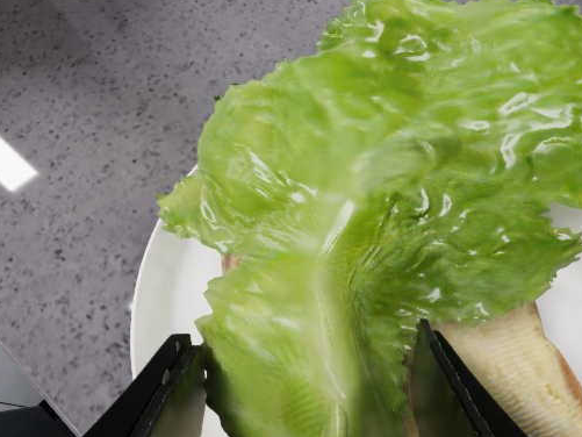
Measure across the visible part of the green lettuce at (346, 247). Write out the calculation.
Physical span ≈ 14.2 cm
Opposite edges: (207, 406), (560, 4)
Span in the image = sqrt((560 - 207)^2 + (406 - 4)^2) = 535 px
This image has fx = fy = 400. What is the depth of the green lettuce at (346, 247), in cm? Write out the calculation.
Depth = focal length * physical span / span in the image = 400 * 14.2 / 535 = 10.6 cm
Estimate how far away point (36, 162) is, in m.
0.201
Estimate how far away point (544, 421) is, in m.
0.125
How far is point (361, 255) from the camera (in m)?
0.106
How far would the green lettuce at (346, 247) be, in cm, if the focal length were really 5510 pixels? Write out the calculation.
Depth = focal length * physical span / span in the image = 5510 * 14.2 / 535 = 146.2 cm
